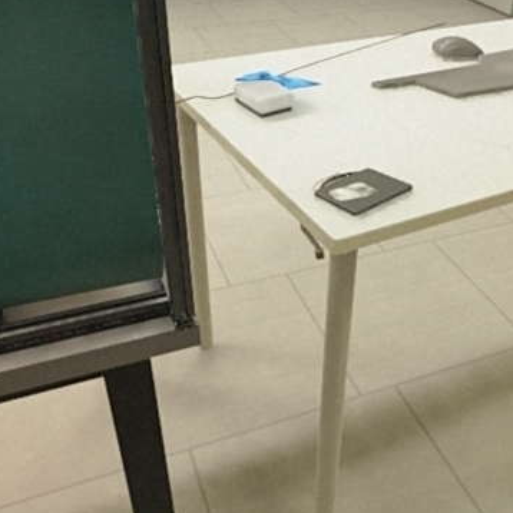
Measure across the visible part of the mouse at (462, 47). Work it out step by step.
Physical size ≈ 10.0 cm
Edges: (431, 47), (480, 47)
Apparent size = 480 − 431 = 49 px
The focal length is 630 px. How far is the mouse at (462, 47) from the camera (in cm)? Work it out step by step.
Depth = focal length × physical size ÷ apparent size = 630 × 10.0 ÷ 49 = 128.6 cm
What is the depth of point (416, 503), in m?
1.27
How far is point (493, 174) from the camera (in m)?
0.92
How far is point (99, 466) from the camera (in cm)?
131.5
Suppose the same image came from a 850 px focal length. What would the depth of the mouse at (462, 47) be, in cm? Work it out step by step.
Depth = focal length × physical size ÷ apparent size = 850 × 10.0 ÷ 49 = 173.5 cm
